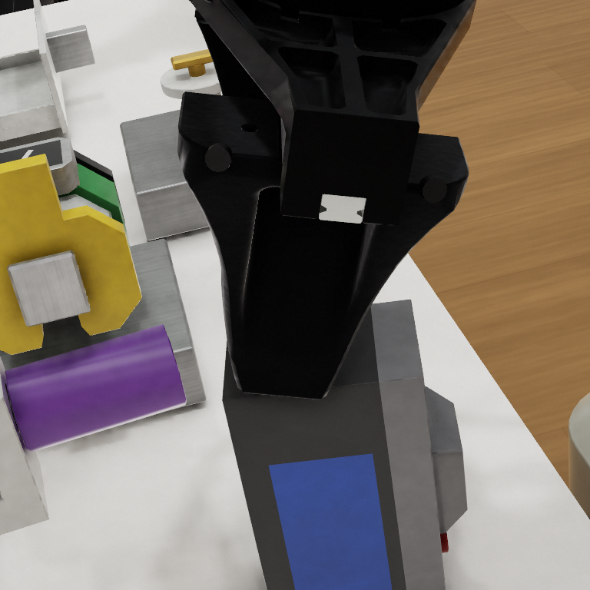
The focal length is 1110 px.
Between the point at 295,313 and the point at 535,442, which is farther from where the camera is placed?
the point at 535,442

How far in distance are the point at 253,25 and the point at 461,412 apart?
22.1 cm

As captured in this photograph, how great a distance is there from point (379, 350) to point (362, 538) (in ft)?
0.182

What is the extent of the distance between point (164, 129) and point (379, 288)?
1.128 ft

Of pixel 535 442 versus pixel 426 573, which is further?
pixel 535 442

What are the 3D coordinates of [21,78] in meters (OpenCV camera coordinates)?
(-0.168, -0.133, 0.680)

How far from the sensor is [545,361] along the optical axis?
1562 millimetres

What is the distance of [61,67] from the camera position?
65.4 centimetres

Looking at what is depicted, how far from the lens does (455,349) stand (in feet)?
1.371

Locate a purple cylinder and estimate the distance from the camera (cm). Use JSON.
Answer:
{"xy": [51, 411], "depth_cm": 20.9}

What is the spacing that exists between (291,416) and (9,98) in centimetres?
44.0

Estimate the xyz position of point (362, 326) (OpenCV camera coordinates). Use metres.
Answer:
(0.018, 0.008, 0.290)

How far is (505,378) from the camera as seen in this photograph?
1.544 meters

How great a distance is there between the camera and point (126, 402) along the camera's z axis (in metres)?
0.213

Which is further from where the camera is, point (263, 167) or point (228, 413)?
point (228, 413)

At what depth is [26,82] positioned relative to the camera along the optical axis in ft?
2.209

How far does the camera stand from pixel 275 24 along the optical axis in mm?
207

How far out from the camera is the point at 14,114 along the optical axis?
61.6 centimetres
